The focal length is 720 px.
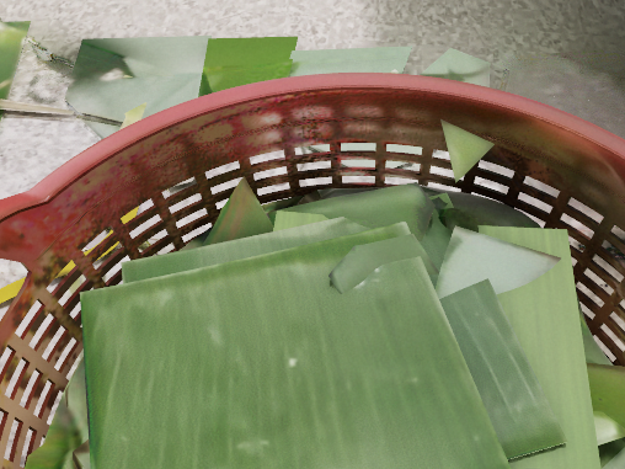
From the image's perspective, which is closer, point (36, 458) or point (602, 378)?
point (36, 458)

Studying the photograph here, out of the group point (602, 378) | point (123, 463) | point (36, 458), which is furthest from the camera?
point (602, 378)

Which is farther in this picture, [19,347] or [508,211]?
[508,211]

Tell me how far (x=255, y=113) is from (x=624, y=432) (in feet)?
0.980

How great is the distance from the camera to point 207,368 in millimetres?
406

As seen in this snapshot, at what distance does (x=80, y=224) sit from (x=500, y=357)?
25.8 centimetres

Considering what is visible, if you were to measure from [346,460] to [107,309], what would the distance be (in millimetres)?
167

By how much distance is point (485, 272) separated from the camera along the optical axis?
437mm

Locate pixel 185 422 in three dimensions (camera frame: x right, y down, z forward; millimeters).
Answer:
(-67, 100, 386)

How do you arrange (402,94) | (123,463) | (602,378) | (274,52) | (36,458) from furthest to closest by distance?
(274,52) > (402,94) > (602,378) > (36,458) > (123,463)

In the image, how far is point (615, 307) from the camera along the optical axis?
1.550 ft

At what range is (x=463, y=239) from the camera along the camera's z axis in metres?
0.444

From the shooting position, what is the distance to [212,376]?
0.403m

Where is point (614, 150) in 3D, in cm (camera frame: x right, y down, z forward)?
(18.4, -5.1, 42.9)

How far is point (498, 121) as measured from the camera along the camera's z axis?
0.464 m

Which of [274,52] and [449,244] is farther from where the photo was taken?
[274,52]

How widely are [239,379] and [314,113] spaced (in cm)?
18.4

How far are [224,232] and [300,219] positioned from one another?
0.052 metres

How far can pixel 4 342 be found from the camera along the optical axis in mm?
403

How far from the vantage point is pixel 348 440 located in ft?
1.236

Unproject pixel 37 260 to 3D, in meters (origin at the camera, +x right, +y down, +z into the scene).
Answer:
(-0.156, 0.015, 0.418)

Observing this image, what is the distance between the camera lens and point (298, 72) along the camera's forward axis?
792 millimetres

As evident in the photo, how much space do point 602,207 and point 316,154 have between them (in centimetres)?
19.3
